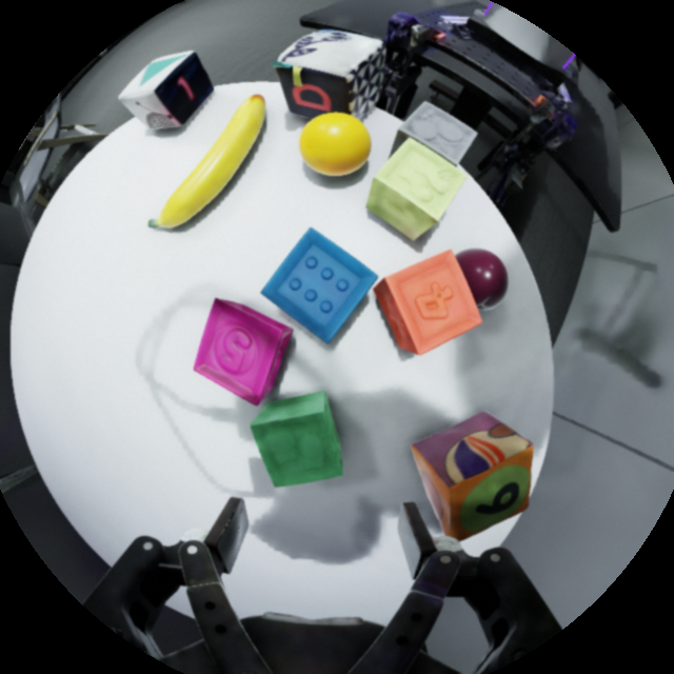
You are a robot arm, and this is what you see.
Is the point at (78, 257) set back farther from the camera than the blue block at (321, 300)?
Yep.
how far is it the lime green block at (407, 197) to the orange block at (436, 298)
Best guess: 0.072 meters.
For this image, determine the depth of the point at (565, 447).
It's roughly 0.602 meters from the lens.
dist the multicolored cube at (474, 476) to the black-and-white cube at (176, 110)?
My estimate is 0.441 meters.
